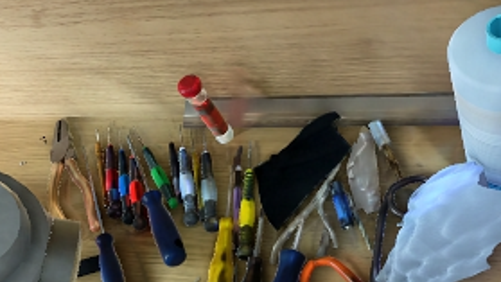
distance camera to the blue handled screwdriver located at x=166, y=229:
59.6 centimetres
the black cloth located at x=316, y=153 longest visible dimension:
10.9 centimetres
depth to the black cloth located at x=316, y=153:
61.1 centimetres
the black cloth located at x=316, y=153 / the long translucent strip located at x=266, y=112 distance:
8.1 centimetres
